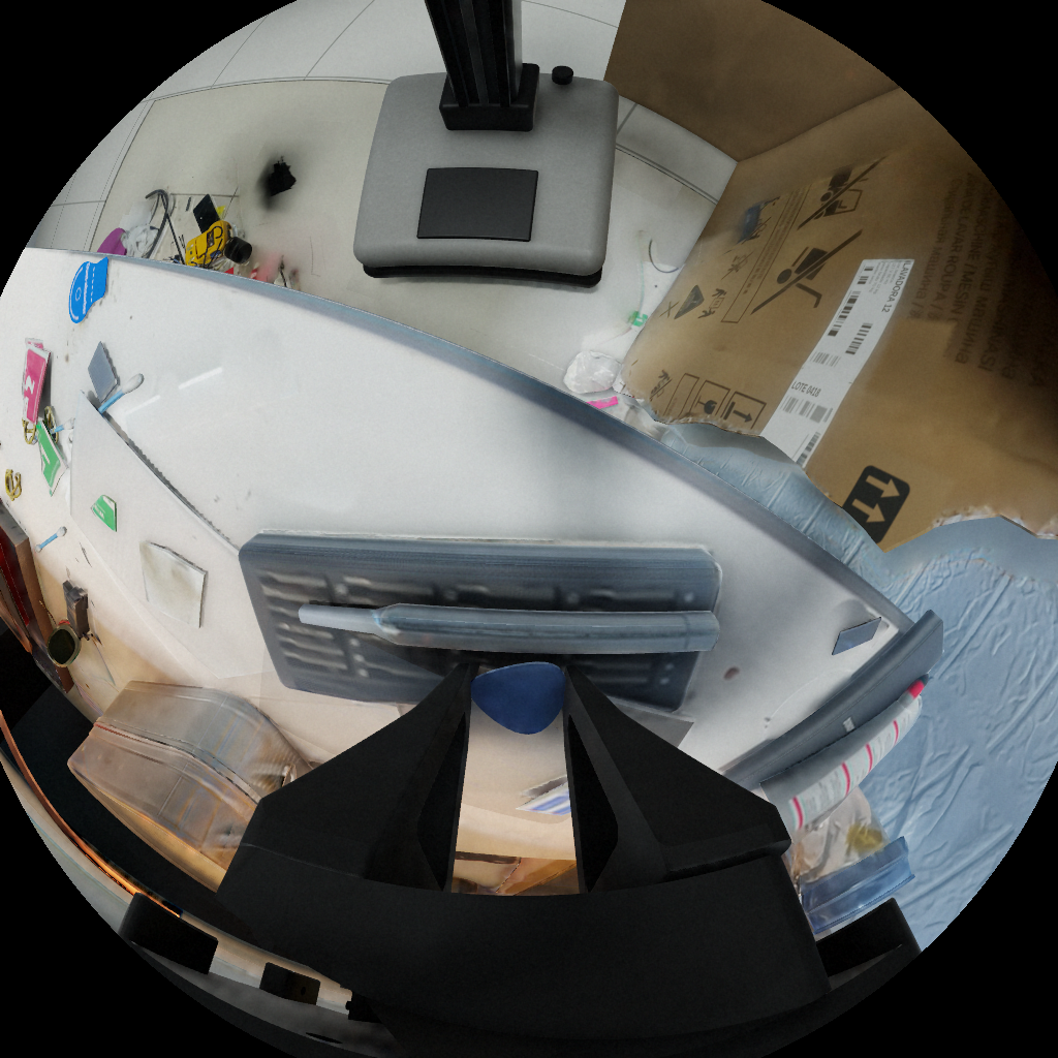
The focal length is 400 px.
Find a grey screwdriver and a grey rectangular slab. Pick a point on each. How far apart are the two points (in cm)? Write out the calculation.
Grey screwdriver: pixel (394, 617), depth ≈ 10.5 cm
Grey rectangular slab: pixel (438, 582), depth ≈ 10.9 cm
Difference across the image ≈ 1.6 cm
Depth difference = 10.9 − 10.5 = 0.4 cm
Straight-line distance = √(difference across the image² + depth difference²) = √(1.6² + 0.4²) = 1.6 cm
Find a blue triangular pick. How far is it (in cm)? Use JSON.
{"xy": [525, 702], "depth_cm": 11.0}
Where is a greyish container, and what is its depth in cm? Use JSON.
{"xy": [208, 717], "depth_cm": 13.8}
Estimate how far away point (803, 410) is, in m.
0.311
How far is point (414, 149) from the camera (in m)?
0.469
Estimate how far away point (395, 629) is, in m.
0.105
